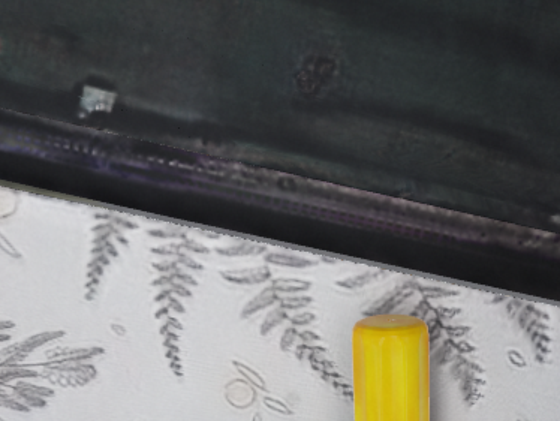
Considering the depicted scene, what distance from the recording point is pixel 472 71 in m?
0.210

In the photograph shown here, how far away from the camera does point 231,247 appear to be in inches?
8.56

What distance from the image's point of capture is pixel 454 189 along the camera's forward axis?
0.214 meters

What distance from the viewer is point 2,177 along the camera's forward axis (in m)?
0.231

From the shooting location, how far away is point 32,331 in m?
0.224

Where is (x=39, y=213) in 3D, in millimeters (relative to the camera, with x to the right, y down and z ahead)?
(-57, 1, 220)

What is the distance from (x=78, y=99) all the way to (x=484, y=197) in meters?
0.099

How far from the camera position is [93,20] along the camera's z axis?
8.50 inches

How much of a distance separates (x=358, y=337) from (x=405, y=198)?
0.036 m

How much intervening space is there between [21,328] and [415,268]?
9.8cm

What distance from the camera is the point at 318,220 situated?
226 millimetres

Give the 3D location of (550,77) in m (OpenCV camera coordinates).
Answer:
(0.064, -0.031, 0.209)

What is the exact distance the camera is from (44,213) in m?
0.220

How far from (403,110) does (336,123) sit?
0.016 meters
